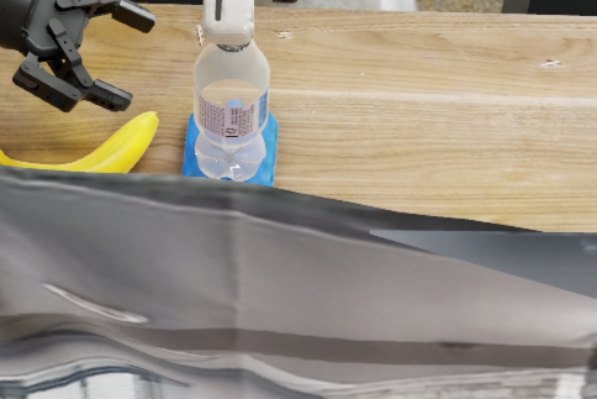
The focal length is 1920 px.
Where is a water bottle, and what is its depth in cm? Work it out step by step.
Pixel: (222, 150)
Endpoints: (193, 109), (267, 109)
Span in pixels = 267 - 193 = 74 px
Physical span ≈ 6.8 cm
Depth = focal length * physical span / span in pixels = 1920 * 6.8 / 74 = 176.4 cm
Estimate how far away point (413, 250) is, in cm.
89.4
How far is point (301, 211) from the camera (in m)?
0.877
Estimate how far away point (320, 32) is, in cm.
197.8
